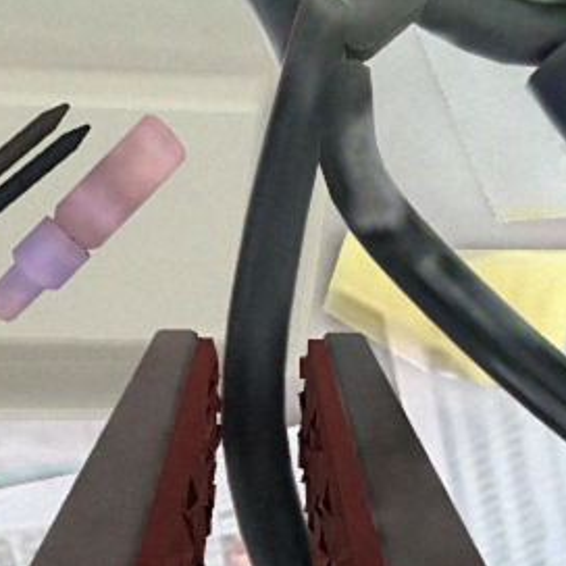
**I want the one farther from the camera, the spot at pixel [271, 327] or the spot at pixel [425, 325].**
Looks like the spot at pixel [425, 325].

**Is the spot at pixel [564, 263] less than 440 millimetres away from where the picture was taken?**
yep

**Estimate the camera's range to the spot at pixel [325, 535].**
It's 44 millimetres away.

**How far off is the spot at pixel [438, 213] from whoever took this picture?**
Around 291 millimetres.

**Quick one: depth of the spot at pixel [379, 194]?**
About 81 millimetres.

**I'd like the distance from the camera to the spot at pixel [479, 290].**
Its depth is about 77 millimetres.

